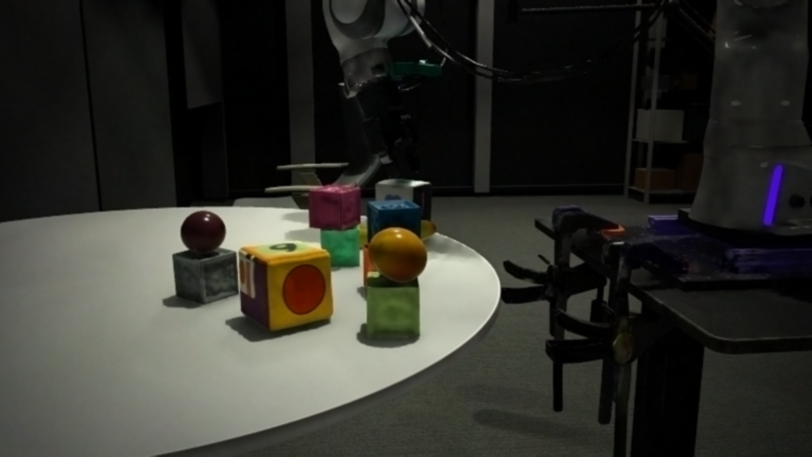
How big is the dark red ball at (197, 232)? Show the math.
Real size ≈ 5.1 cm
Opposite edges: (181, 232), (225, 232)
Apparent size = 225 − 181 = 44 px
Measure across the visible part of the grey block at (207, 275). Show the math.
Real size ≈ 7.4 cm
Opposite edges: (174, 278), (237, 274)
Apparent size = √((237 − 174)² + (278 − 274)²) = 63 px
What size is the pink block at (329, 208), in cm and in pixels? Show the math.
Real size ≈ 7.4 cm
Opposite edges: (308, 208), (360, 208)
Apparent size = 360 − 308 = 52 px
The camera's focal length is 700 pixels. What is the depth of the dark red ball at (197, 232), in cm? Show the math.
Depth = focal length × real size / apparent size = 700 × 5.1 / 44 = 81.1 cm
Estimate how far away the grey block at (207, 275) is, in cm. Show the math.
Depth = focal length × real size / apparent size = 700 × 7.4 / 63 = 82.2 cm
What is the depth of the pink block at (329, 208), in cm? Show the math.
Depth = focal length × real size / apparent size = 700 × 7.4 / 52 = 99.6 cm
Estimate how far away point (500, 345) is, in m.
2.703
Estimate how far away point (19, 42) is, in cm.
204.9
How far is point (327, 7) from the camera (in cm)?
118.9
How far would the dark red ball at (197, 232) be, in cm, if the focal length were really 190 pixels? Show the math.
Depth = focal length × real size / apparent size = 190 × 5.1 / 44 = 22.0 cm
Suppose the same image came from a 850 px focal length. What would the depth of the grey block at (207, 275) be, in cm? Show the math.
Depth = focal length × real size / apparent size = 850 × 7.4 / 63 = 99.8 cm
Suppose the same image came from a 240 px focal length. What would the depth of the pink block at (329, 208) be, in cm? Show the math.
Depth = focal length × real size / apparent size = 240 × 7.4 / 52 = 34.2 cm
